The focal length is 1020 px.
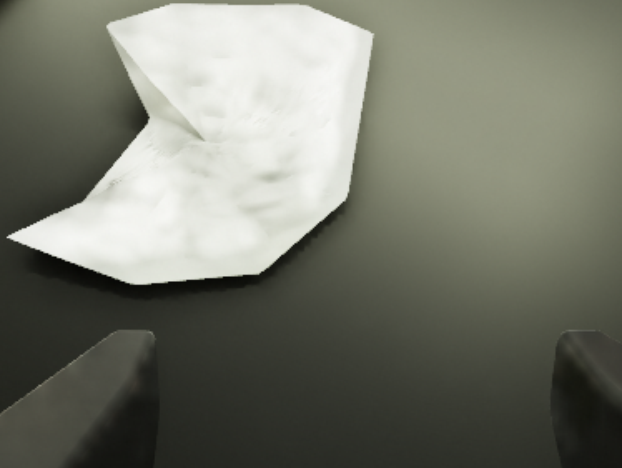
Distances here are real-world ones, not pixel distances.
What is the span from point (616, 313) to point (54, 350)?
0.128 meters

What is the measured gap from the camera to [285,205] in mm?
229

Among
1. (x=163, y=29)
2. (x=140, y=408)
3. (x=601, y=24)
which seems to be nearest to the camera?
(x=140, y=408)

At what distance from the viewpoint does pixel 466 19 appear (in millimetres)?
245

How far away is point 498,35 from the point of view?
24.4 cm

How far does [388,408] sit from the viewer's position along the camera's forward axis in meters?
0.228

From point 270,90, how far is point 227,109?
11mm

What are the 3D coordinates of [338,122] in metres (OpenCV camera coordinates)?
(0.006, -0.026, 0.235)

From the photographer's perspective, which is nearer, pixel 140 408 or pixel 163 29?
pixel 140 408

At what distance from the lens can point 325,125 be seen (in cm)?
23.6

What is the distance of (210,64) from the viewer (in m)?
0.230

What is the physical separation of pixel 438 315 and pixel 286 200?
43mm

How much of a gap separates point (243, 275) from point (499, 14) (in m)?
0.088

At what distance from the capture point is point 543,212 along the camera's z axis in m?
0.236

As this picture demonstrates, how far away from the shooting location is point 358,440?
8.91 inches

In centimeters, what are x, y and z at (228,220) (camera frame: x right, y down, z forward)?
(-1.9, -0.3, 22.9)

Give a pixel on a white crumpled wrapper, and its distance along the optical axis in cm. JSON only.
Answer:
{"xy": [225, 167], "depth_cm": 22.9}
